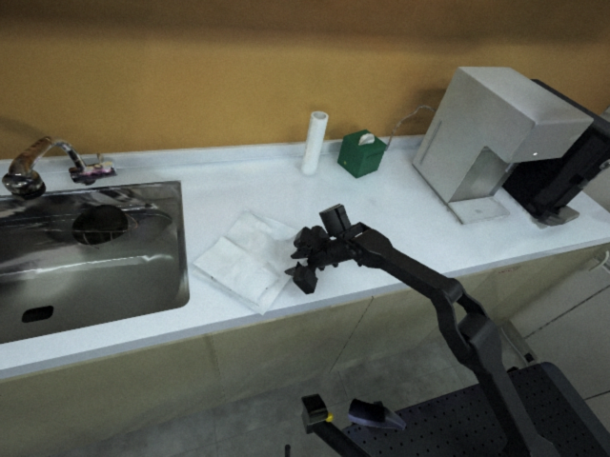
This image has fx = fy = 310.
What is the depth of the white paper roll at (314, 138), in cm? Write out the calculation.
Real size ≈ 22.1 cm
Opposite edges: (307, 175), (320, 111)
Size in pixels = √((320 − 307)² + (175 − 111)²) = 65 px
Distance = focal length × real size ÷ size in pixels = 310 × 22.1 ÷ 65 = 105.4 cm
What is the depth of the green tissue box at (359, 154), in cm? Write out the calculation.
Real size ≈ 15.7 cm
Opposite edges: (347, 171), (374, 135)
Size in pixels = √((374 − 347)² + (171 − 135)²) = 45 px
Distance = focal length × real size ÷ size in pixels = 310 × 15.7 ÷ 45 = 108.2 cm
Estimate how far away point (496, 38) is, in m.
1.095
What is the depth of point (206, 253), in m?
0.817
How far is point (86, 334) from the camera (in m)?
0.667
